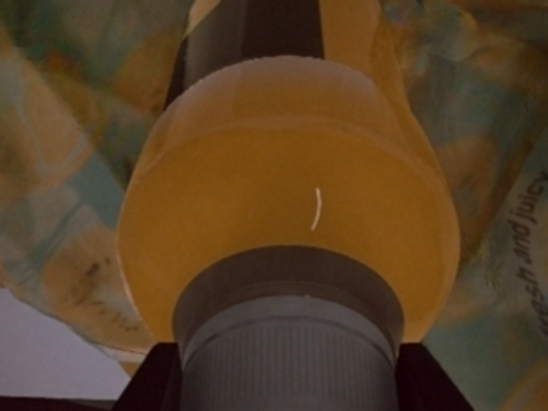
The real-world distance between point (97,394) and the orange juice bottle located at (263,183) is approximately 262 millimetres.
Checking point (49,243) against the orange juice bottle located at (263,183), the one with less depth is the orange juice bottle located at (263,183).
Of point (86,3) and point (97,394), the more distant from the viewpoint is point (97,394).
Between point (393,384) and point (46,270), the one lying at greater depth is point (46,270).
